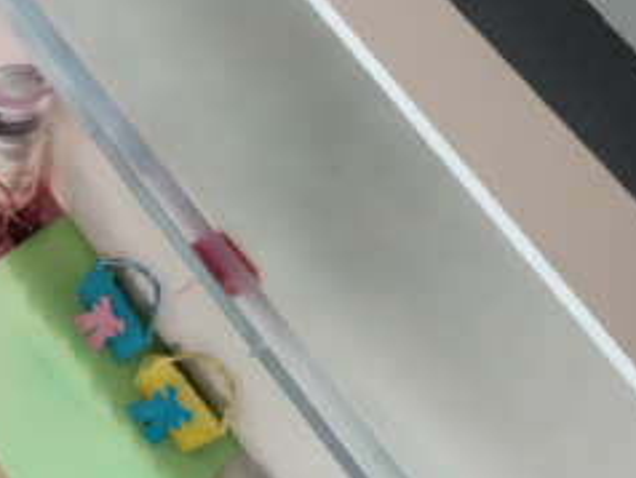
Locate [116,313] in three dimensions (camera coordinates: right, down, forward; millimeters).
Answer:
(-245, 90, 831)

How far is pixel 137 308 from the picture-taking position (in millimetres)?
883

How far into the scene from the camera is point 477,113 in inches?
51.35

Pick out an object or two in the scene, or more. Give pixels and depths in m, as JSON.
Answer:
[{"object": "blue mini paper handbag", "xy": [113, 313], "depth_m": 0.833}, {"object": "water bottle", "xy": [12, 156], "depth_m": 0.738}]

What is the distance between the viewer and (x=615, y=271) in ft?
4.240

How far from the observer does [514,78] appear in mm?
1389

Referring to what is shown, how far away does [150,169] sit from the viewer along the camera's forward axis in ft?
2.090

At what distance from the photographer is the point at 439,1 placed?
54.66 inches

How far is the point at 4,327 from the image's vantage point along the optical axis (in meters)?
0.803

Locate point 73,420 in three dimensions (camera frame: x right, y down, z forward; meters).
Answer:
(-0.285, 0.210, 0.798)

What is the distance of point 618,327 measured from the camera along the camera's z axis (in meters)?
1.239
